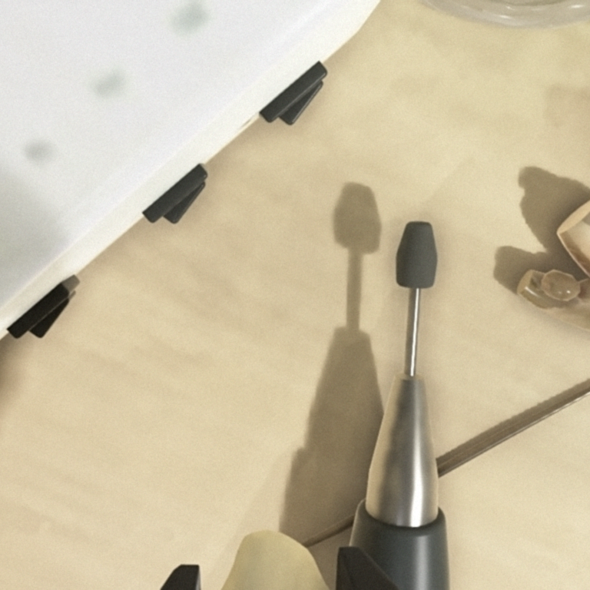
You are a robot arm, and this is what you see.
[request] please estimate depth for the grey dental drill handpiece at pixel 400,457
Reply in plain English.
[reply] 16.4 centimetres or so.
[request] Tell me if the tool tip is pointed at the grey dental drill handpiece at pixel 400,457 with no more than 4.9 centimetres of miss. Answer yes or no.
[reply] yes
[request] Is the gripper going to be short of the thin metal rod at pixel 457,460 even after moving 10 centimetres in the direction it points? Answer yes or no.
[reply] no
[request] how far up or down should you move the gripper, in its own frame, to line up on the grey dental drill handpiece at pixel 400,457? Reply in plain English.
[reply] The gripper's vertical error to the grey dental drill handpiece at pixel 400,457, expressed in its own frame, is 1.5 centimetres down.
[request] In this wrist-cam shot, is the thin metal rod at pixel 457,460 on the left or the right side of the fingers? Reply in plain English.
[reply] For the thin metal rod at pixel 457,460, it's right.
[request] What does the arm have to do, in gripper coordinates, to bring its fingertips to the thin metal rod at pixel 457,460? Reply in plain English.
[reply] Measured from the fingertips in the gripper's own frame, the thin metal rod at pixel 457,460 lies 4.5 centimetres right, 2.6 centimetres down and 6.9 centimetres forward.
